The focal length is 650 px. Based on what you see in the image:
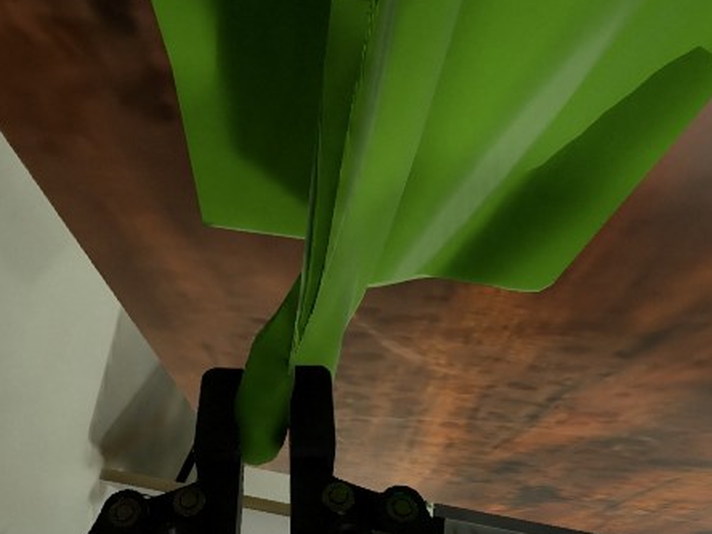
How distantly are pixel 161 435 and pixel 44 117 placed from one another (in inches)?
61.37

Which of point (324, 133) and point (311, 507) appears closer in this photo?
point (324, 133)

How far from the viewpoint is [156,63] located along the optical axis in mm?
168

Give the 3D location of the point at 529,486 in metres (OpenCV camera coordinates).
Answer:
(0.135, 0.174, 0.534)

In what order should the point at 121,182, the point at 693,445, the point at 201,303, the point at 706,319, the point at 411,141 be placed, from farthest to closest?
the point at 693,445
the point at 201,303
the point at 706,319
the point at 121,182
the point at 411,141

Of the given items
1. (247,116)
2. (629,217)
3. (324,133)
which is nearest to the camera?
(324,133)

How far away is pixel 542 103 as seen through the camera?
15.2 centimetres

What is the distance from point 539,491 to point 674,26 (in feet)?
1.557

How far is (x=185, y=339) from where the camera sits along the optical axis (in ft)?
1.168

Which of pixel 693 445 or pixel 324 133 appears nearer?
pixel 324 133

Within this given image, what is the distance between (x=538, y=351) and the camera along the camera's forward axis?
0.976 feet

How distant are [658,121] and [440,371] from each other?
200 millimetres

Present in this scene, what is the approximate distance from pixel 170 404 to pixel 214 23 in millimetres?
1642

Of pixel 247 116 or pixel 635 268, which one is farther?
pixel 635 268

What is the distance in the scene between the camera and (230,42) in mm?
154

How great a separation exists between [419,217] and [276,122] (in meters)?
0.048

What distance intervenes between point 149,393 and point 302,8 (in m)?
1.488

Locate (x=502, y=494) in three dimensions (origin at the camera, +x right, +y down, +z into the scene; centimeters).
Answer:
(12.4, 19.7, 58.0)

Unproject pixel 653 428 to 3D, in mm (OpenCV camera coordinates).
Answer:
(155, 86, 364)

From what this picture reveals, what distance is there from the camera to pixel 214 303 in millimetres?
305

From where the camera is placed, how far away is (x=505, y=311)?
267 mm

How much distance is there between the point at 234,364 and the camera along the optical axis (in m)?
0.382

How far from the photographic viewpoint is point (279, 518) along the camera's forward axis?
3.936 feet
